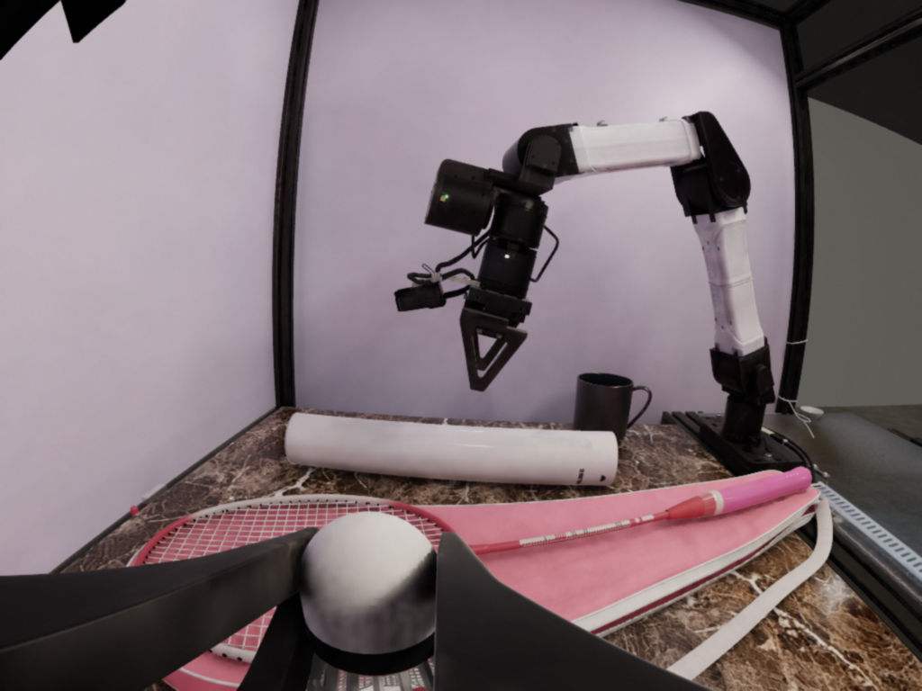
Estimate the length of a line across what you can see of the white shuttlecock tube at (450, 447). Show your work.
Actual span ≈ 6.3 cm
Endpoints: (449, 479), (452, 425)
Span in pixels = sqrt((452 - 449)^2 + (479 - 425)^2) = 54 px
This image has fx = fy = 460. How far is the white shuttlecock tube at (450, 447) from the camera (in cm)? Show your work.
Distance = focal length * actual span / span in pixels = 460 * 6.3 / 54 = 53.7 cm
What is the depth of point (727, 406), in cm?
58.5
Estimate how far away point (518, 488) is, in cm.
51.5
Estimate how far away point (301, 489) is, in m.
0.479
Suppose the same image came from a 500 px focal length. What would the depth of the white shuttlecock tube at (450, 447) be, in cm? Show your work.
Distance = focal length * actual span / span in pixels = 500 * 6.3 / 54 = 58.3 cm
